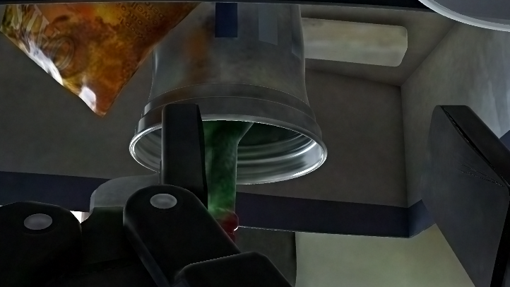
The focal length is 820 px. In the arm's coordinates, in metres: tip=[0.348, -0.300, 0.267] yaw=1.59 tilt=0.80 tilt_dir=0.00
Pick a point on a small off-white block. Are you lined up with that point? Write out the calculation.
Small off-white block: at (368, 49)
Where the gripper would land if lowered vertically: above the image
Gap right in the image ≈ 0.103 m
Gap up in the image ≈ -0.305 m
Image right, in the arm's axes = (cos(yaw), sin(yaw)) = (cos(1.59), sin(1.59)) = (-0.019, 1.000)
Image up, in the arm's axes = (-sin(yaw), cos(yaw)) = (-1.000, -0.019)
Move = gap right × image right + gap up × image up = 0.103 × (-0.019, 1.000) + (-0.305) × (-1.000, -0.019) = (0.303, 0.109) m
Target = tip + move = (0.348, -0.300) + (0.303, 0.109) = (0.651, -0.191) m
Length of the move = √(0.303² + 0.109²) = 0.322 m
Lined up (within 0.02 m)? 0.322 ≥ 0.02, so no
